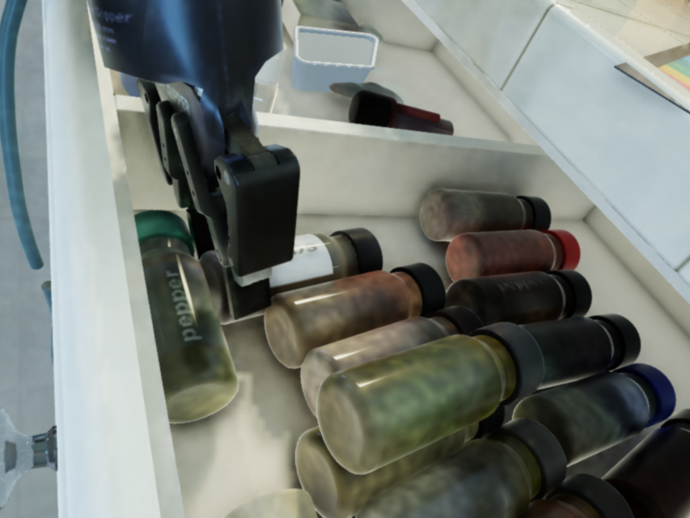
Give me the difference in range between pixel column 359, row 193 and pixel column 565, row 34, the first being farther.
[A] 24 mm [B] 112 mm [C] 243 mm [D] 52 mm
[B]
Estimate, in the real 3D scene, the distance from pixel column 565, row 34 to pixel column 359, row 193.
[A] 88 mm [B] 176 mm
[B]
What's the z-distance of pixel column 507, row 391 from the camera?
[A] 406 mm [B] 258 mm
[B]
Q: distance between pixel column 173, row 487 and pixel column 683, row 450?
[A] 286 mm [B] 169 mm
[A]
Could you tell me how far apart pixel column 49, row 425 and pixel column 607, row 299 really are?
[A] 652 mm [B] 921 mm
[B]
